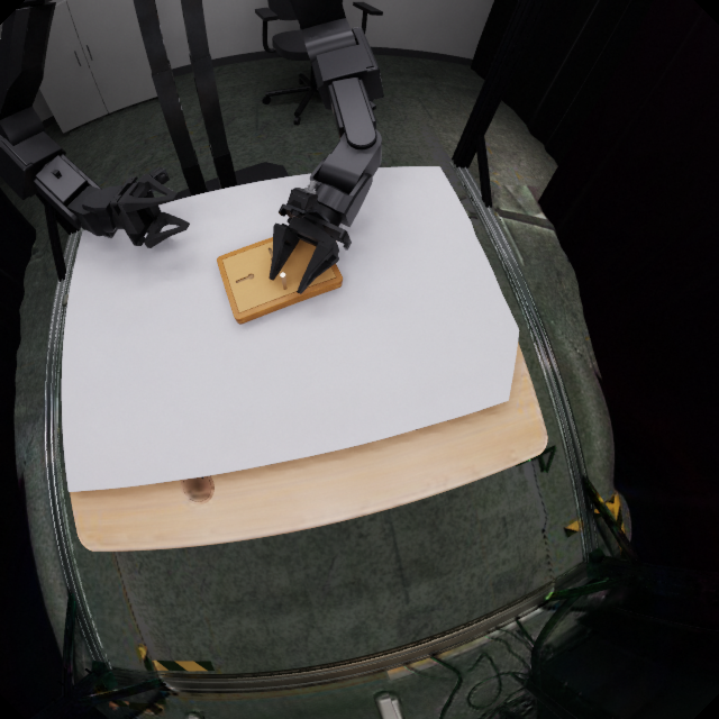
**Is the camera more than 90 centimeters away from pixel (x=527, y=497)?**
Yes.

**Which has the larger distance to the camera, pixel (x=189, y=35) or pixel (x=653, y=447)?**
pixel (x=653, y=447)

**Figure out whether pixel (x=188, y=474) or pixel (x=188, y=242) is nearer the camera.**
pixel (x=188, y=474)

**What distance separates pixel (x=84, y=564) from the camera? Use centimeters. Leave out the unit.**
86.0

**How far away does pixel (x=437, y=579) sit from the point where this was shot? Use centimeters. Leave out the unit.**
103.5

